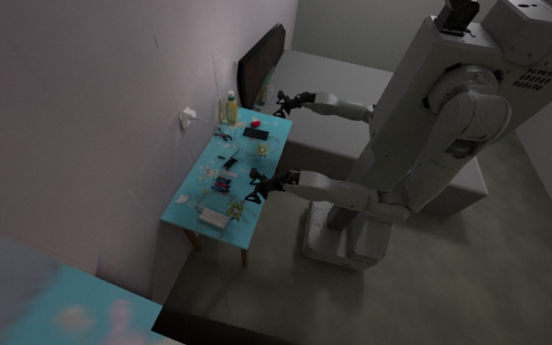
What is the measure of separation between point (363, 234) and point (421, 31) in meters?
1.171

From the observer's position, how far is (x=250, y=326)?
4.968ft

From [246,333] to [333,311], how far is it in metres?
0.610

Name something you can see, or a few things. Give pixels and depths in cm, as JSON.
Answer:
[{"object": "white power bank", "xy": [208, 217], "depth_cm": 114.5}]

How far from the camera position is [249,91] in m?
1.877

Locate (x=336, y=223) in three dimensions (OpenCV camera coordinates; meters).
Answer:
(0.419, 0.354, 1.626)

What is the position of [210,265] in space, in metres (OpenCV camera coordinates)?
(-0.499, 0.690, 1.693)

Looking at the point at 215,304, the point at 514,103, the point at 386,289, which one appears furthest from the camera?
the point at 386,289

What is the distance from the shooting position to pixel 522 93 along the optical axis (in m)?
0.669

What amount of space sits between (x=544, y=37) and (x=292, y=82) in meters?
1.989

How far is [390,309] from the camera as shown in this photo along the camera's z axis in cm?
167.3

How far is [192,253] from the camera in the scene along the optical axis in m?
1.728

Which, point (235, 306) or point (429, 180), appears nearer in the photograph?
point (429, 180)

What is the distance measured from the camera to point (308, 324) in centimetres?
156.1

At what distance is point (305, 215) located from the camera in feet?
6.599

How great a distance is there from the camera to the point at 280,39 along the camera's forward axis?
245.2cm

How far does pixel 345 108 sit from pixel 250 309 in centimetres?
143.3

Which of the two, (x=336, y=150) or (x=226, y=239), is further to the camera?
(x=336, y=150)
